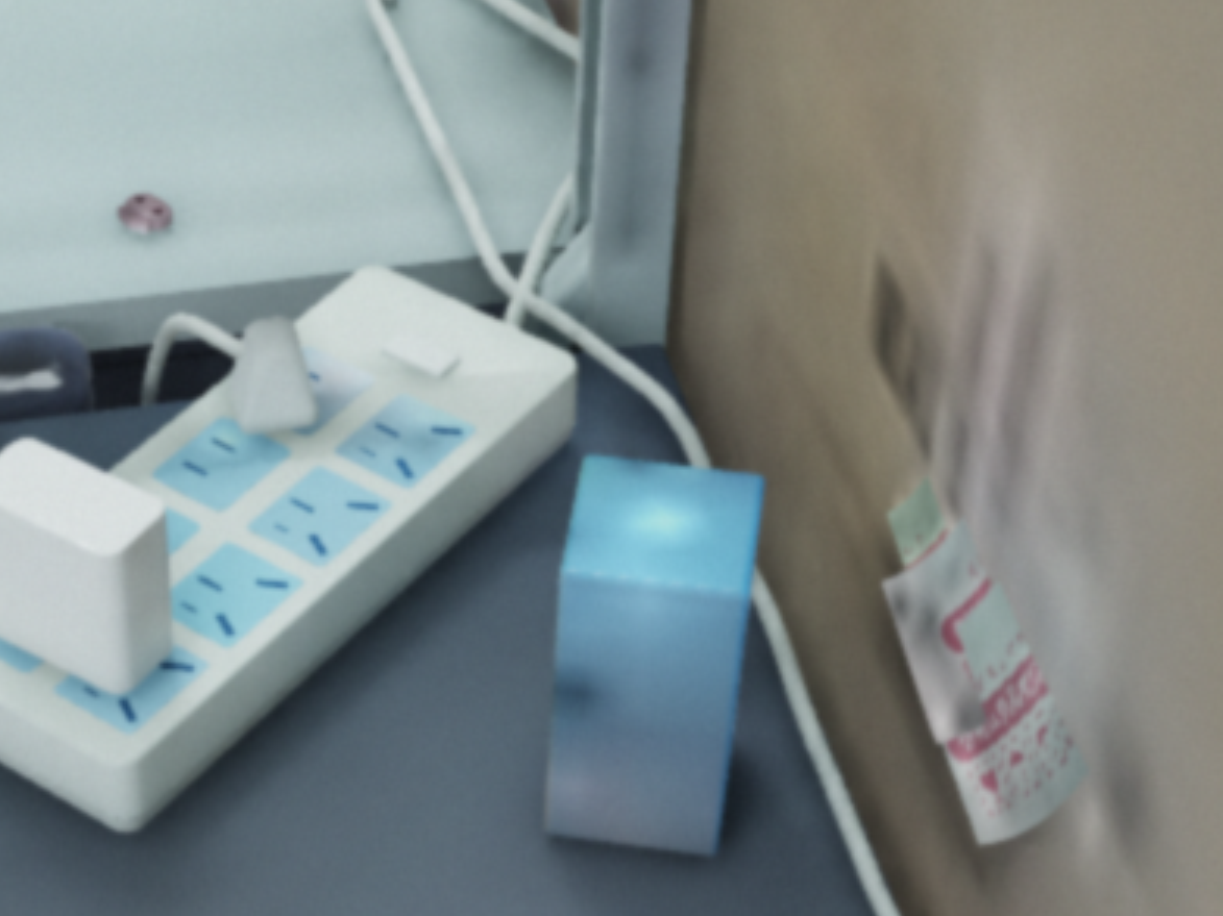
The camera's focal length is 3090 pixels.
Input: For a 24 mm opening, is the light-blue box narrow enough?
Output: no
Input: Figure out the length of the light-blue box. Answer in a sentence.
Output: That's around 114 mm.
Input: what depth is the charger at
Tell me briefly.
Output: 880 mm, roughly.
